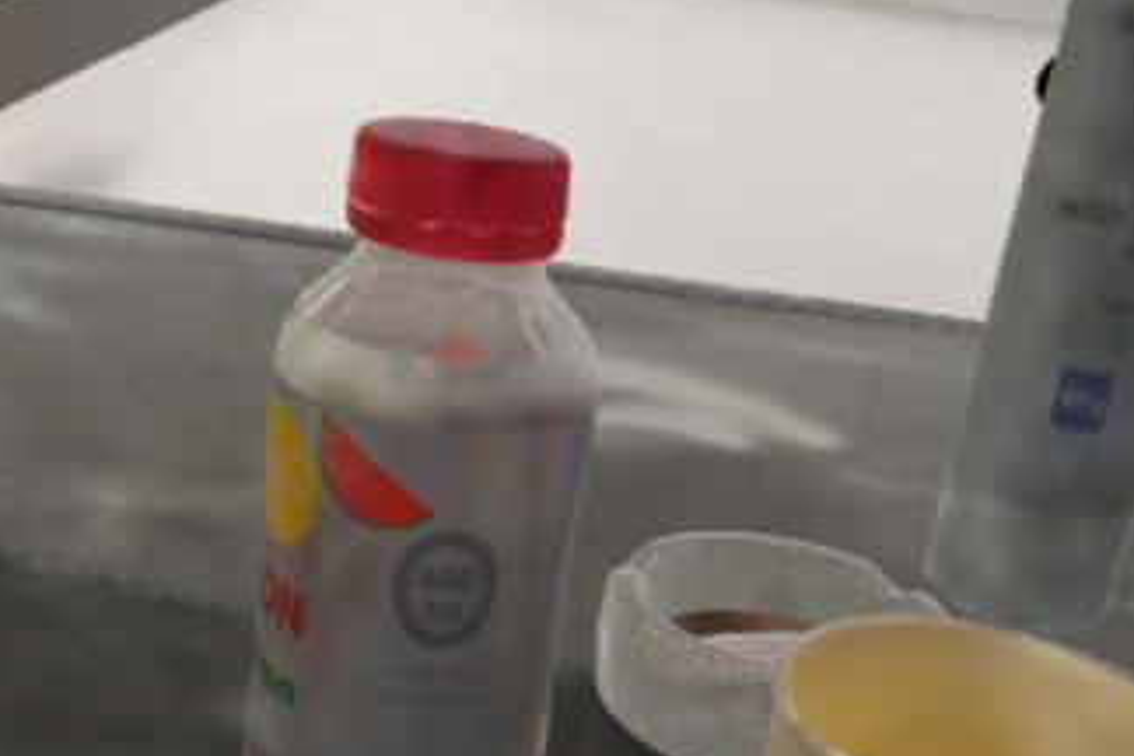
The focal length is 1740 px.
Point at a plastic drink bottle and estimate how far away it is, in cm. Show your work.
Position in the image: (351, 687)
Edge pixels: (255, 628), (555, 670)
Size in the image = √((555 - 255)² + (670 - 628)²) = 303 px
True size ≈ 5.8 cm
Depth = focal length × true size / size in the image = 1740 × 5.8 / 303 = 33.3 cm
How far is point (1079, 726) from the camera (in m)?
0.390
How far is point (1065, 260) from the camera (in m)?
0.281
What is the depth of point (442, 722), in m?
0.321
